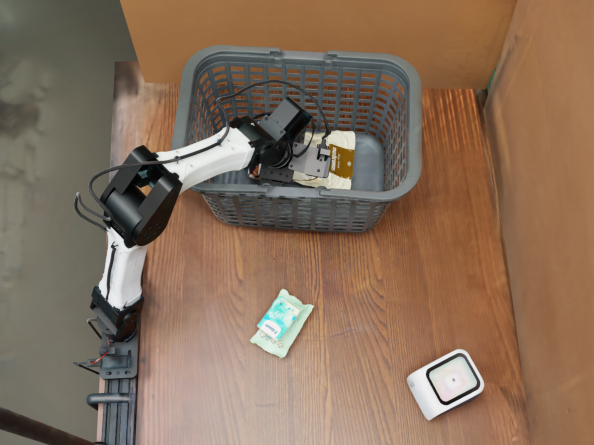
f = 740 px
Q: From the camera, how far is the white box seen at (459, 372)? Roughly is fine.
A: It's roughly 1.4 meters from the lens.
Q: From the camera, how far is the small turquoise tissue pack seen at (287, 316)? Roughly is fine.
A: It's roughly 1.4 meters from the lens.
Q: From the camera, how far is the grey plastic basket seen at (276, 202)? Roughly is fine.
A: It's roughly 1.4 meters from the lens.
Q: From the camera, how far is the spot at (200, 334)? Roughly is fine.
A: It's roughly 1.5 meters from the lens.
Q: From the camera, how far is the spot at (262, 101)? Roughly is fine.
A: It's roughly 1.5 meters from the lens.
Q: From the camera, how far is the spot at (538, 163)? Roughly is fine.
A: It's roughly 1.3 meters from the lens.
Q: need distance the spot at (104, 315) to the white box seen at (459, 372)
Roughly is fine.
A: Just about 0.7 meters.
